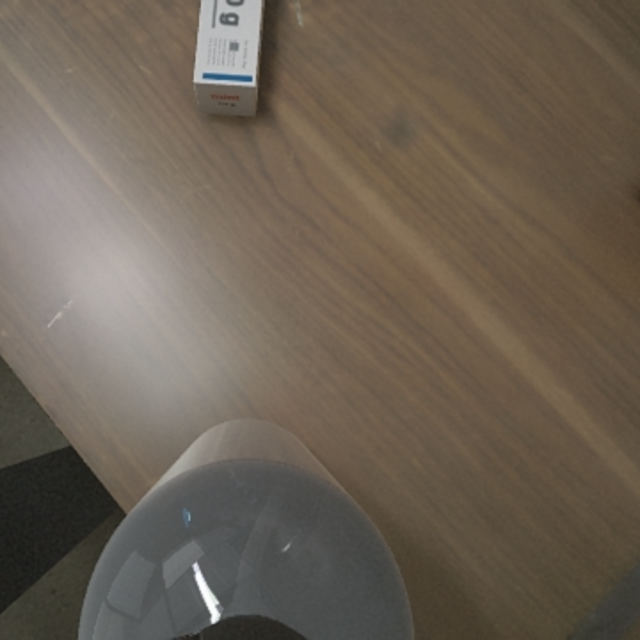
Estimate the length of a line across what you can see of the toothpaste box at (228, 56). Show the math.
Actual span ~ 3.5 cm
Endpoints: (195, 54), (259, 58)
Span in pixels = sqrt((259 - 195)**2 + (58 - 54)**2) = 64 px
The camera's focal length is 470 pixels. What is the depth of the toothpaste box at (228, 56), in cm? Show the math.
Distance from the camera = focal length * actual span / span in pixels = 470 * 3.5 / 64 = 25.7 cm
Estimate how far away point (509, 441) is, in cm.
25.8
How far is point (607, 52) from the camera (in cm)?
28.9
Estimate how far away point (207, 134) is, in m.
0.282
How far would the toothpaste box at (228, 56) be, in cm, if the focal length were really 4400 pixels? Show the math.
Distance from the camera = focal length * actual span / span in pixels = 4400 * 3.5 / 64 = 240.6 cm
